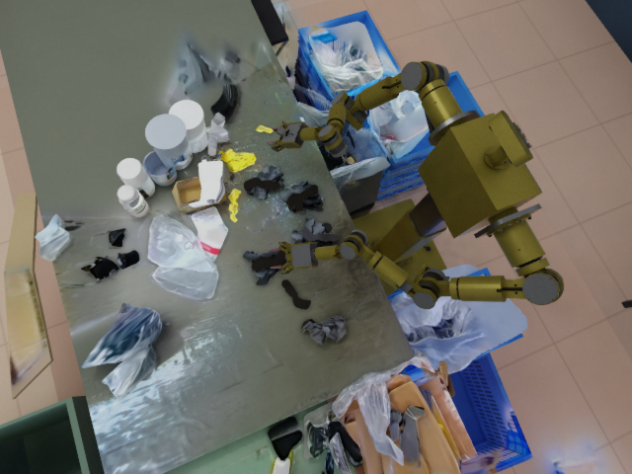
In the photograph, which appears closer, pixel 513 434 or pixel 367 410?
pixel 367 410

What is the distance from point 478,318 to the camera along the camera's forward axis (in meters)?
1.908

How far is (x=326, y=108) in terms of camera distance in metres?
2.339

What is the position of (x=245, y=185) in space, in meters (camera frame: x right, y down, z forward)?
(-0.306, -0.224, 1.732)

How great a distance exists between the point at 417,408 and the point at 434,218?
72.6cm

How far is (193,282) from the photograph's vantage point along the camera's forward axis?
1.613 meters

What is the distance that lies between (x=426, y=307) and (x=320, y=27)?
1.748m

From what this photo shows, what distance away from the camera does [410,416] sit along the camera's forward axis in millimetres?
1535

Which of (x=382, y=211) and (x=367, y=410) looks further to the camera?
(x=382, y=211)

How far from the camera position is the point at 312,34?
2.309 meters

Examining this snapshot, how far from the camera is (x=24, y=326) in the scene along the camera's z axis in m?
1.521

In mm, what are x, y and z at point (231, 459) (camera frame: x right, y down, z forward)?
(-316, 833, 1495)

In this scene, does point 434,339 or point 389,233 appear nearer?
point 434,339

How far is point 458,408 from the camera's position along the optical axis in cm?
236.1

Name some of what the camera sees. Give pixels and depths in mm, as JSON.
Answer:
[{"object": "clear plastic bag", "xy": [372, 389], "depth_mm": 1502}]

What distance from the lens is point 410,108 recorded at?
2168 millimetres

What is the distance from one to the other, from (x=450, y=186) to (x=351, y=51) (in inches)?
50.04

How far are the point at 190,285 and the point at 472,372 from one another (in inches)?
63.63
